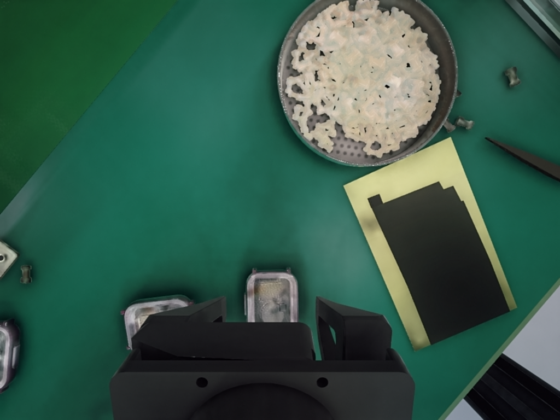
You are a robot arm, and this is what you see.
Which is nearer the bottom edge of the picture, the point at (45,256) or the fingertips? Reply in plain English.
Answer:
The fingertips are nearer the bottom of the picture than the point at (45,256).
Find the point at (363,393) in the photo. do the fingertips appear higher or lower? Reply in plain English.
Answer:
The fingertips are higher in the photo.
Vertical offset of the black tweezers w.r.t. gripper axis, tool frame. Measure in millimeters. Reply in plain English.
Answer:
In the tool frame, the up-or-down offset from the tool line to the black tweezers is 88 mm up.
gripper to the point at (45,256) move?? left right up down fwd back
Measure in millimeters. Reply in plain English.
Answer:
The gripper-frame move from the fingertips to the point at (45,256) is 159 mm left, 25 mm up and 22 mm forward.
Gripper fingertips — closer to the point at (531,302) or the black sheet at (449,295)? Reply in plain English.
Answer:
Among the point at (531,302) and the black sheet, the end effector's fingertips are closer to the black sheet.
